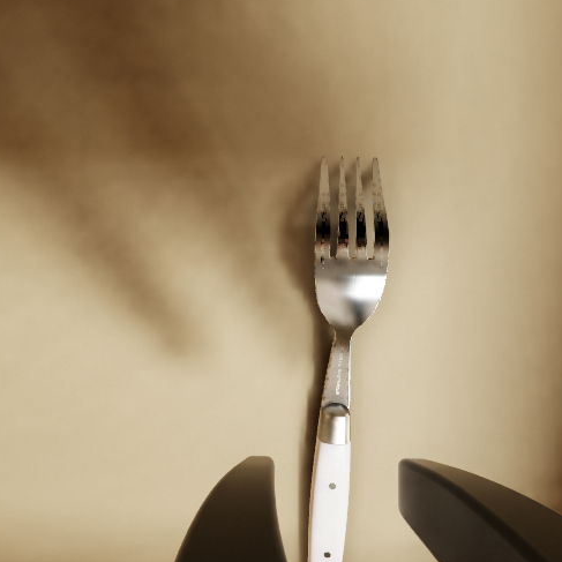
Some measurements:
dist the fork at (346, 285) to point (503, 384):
3.3 in
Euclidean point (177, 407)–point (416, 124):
5.8 in
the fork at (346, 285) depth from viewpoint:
6.4 in
